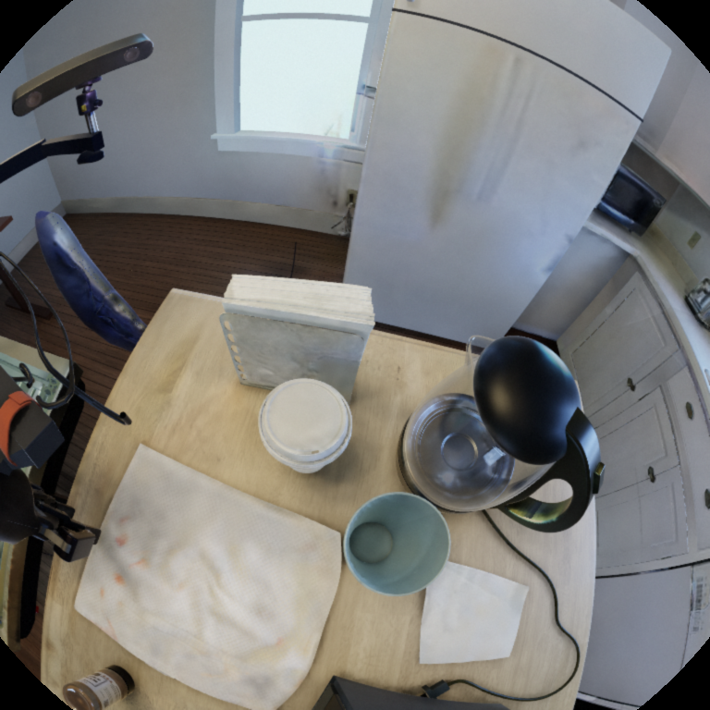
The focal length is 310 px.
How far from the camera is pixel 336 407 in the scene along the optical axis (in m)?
0.286

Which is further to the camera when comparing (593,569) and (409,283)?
(409,283)

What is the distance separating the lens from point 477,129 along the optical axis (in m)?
0.751

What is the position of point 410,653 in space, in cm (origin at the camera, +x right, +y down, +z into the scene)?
(6.5, 35.2, 24.5)

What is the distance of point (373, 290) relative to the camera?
1.416 m

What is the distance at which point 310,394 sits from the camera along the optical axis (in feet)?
0.950

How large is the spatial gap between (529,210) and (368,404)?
0.993 meters

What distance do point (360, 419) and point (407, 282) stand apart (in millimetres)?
1036

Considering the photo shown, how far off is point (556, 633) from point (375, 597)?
0.292m

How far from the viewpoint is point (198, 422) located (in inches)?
14.68

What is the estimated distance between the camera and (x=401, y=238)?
3.801 feet

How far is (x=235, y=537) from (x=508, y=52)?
4.063 feet

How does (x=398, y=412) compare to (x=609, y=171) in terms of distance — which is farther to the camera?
(x=609, y=171)

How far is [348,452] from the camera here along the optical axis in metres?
0.385

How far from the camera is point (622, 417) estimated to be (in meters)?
1.060

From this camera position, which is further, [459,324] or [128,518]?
[459,324]

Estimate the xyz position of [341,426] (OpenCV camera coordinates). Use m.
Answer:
(-0.012, 0.064, 0.275)
